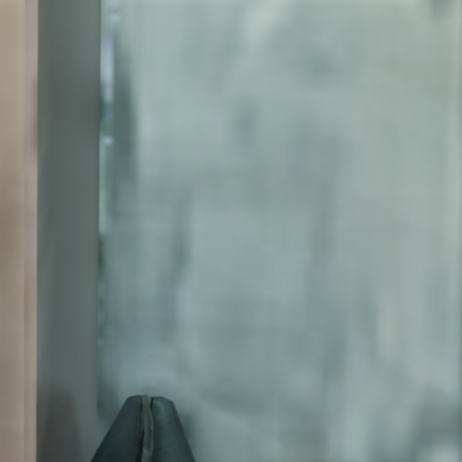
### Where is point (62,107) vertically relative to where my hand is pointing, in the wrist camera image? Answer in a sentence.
Measured in the wrist cam image, point (62,107)'s vertical distance from the end effector's aim line is 4.9 cm up.

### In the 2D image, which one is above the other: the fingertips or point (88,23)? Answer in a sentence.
Point (88,23) appears above the fingertips in the 2D image.

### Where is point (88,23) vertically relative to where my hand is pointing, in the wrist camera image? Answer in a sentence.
Measured in the wrist cam image, point (88,23)'s vertical distance from the end effector's aim line is 5.6 cm up.

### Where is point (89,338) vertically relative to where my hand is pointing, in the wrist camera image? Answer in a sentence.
Measured in the wrist cam image, point (89,338)'s vertical distance from the end effector's aim line is 1.4 cm up.

